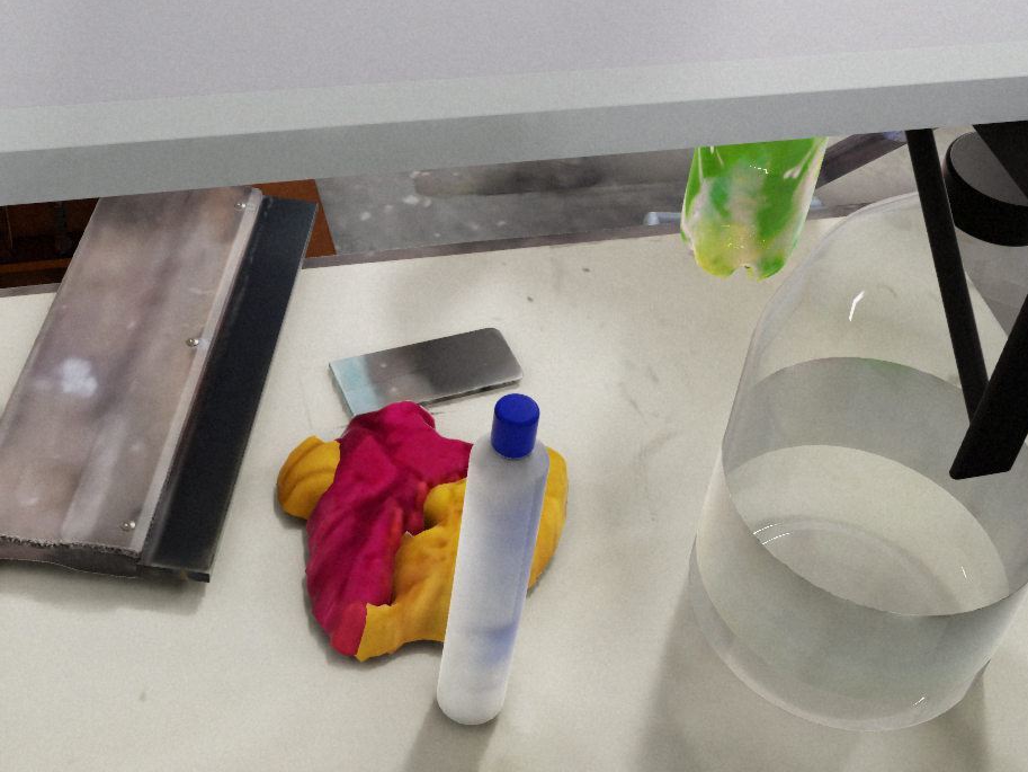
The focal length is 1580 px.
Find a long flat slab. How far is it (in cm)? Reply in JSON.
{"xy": [116, 380], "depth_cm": 83.9}
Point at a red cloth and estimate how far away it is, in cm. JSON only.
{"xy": [374, 503], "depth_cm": 79.9}
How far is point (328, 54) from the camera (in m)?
0.350
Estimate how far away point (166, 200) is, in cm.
94.7
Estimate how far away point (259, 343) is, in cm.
87.7
